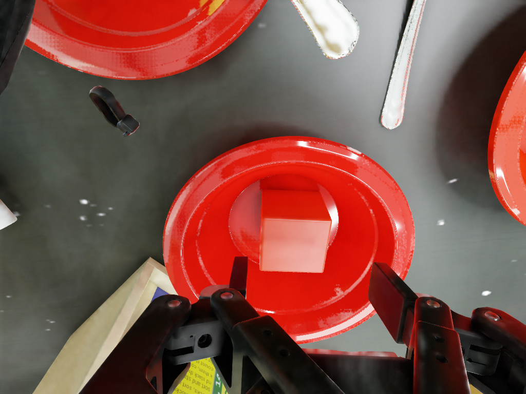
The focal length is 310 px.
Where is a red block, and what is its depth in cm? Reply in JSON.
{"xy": [288, 220], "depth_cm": 20.3}
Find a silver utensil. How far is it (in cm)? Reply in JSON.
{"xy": [401, 76], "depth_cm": 20.6}
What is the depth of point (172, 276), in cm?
22.1
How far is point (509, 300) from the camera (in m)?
0.304
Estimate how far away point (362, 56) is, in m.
0.203
